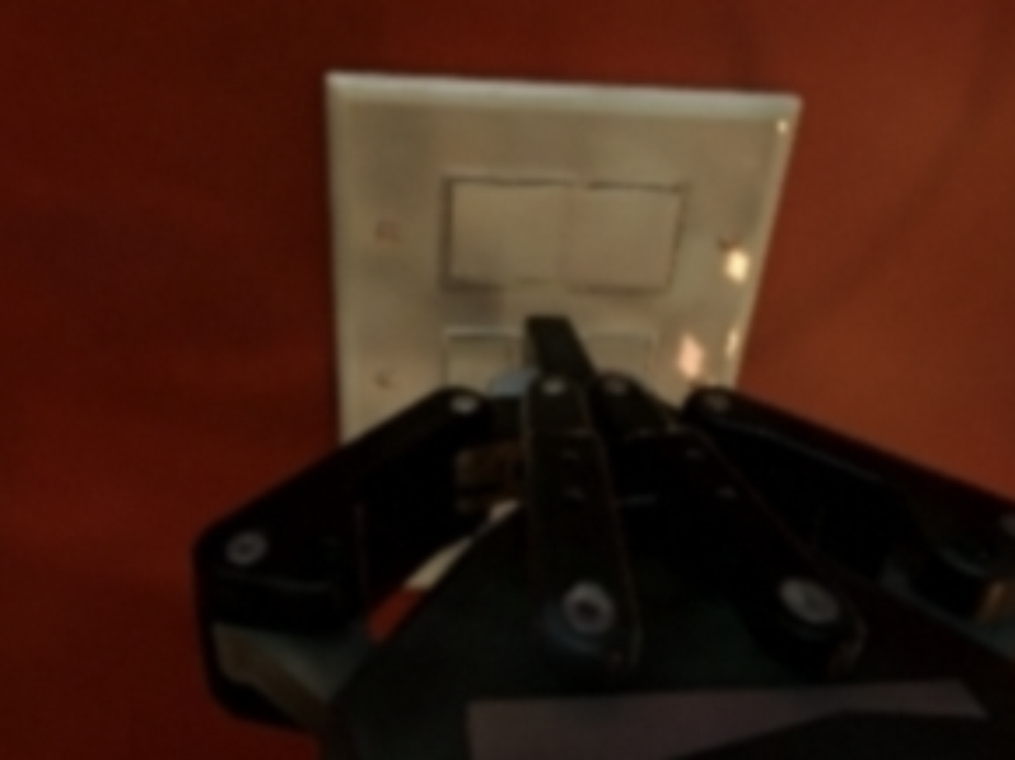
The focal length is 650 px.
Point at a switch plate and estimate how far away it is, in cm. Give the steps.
Pixel: (404, 295)
Edges: (332, 259), (763, 259)
Span in pixels = 763 - 332 = 431 px
True span ~ 12.1 cm
Depth = focal length * true span / span in pixels = 650 * 12.1 / 431 = 18.2 cm
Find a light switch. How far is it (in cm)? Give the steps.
Pixel: (621, 222)
Edges: (451, 229), (671, 239)
Span in pixels = sqrt((671 - 451)**2 + (239 - 229)**2) = 220 px
True span ~ 5.9 cm
Depth = focal length * true span / span in pixels = 650 * 5.9 / 220 = 17.4 cm
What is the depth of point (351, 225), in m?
0.173
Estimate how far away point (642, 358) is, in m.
0.194
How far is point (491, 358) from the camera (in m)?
0.190
